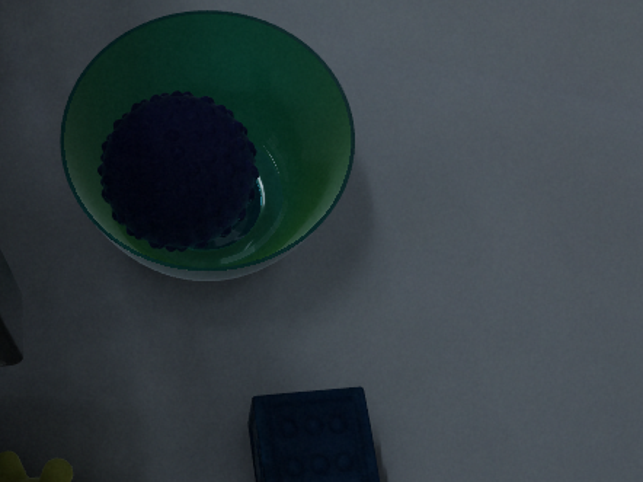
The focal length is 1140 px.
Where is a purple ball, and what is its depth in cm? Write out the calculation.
Pixel: (172, 160)
Edge pixels: (142, 99), (213, 240)
Apparent span = sqrt((213 - 142)^2 + (240 - 99)^2) = 158 px
True span: about 8.4 cm
Distance from the camera = focal length * true span / apparent span = 1140 * 8.4 / 158 = 60.6 cm
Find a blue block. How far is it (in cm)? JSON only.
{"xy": [309, 453], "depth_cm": 54.0}
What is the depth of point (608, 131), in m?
0.682
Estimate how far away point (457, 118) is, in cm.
68.8
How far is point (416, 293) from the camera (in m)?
0.635
